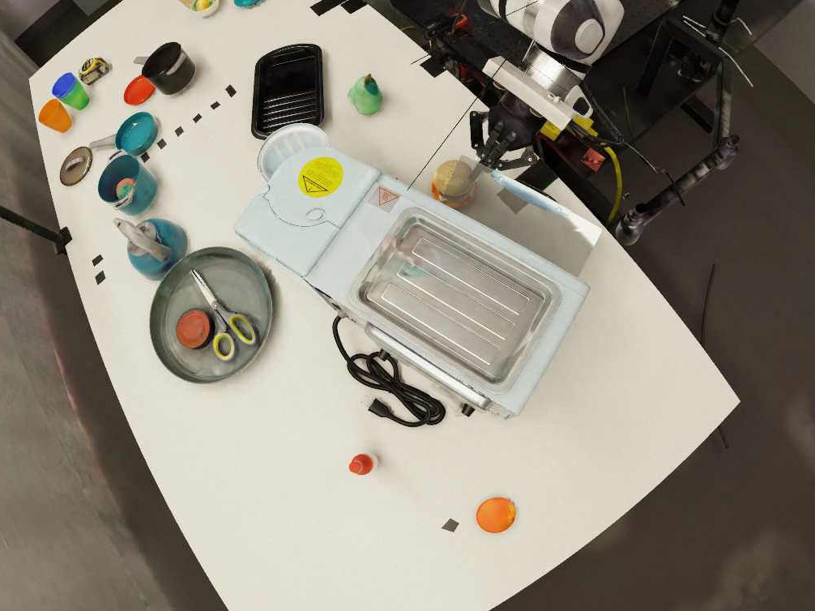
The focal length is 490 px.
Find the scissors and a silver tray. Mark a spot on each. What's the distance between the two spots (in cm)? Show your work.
Scissors: pixel (226, 314), depth: about 84.0 cm
Silver tray: pixel (449, 308), depth: about 57.9 cm
Offset in the image plane: about 34.5 cm
Depth offset = 84.0 - 57.9 = 26.1 cm
Distance = sqrt(offset in the image plane^2 + depth offset^2) = sqrt(34.5^2 + 26.1^2) = 43.3 cm
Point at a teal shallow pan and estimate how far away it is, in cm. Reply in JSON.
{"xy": [135, 130], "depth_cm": 106.5}
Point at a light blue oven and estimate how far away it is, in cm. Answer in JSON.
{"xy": [311, 203], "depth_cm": 65.1}
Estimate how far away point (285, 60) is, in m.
1.025
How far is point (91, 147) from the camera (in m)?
1.061
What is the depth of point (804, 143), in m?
1.414
